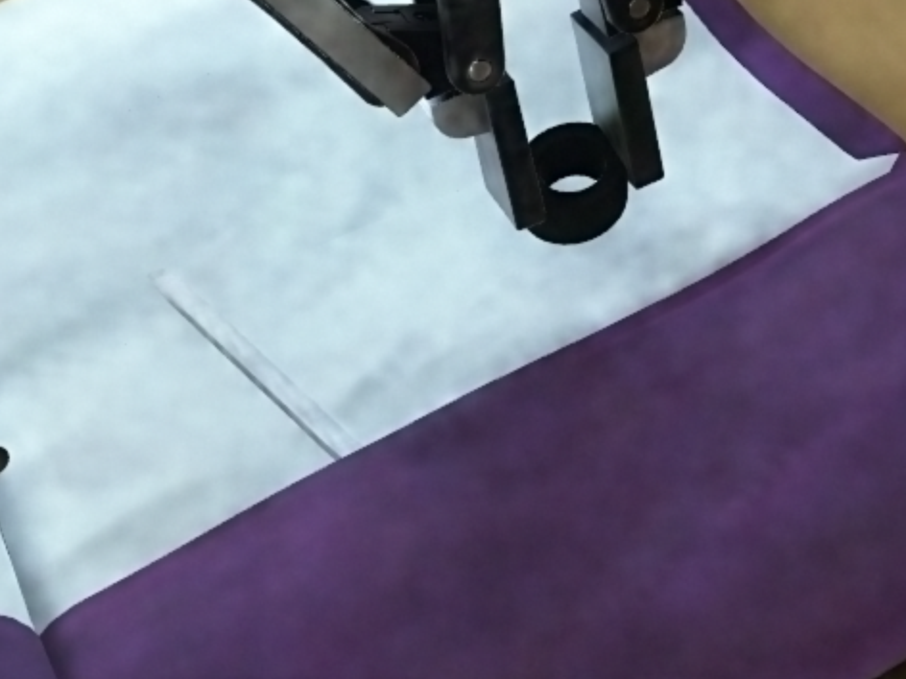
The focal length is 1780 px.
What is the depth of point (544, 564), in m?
0.36
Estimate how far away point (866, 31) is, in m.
0.47
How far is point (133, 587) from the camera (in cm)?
37.7
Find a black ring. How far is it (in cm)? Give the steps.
Pixel: (574, 213)
Edge pixels: (577, 123), (577, 243)
Size in pixels = 243 - 123 = 120 px
True size ≈ 2.8 cm
Distance = focal length · true size / size in pixels = 1780 · 2.8 / 120 = 41.5 cm
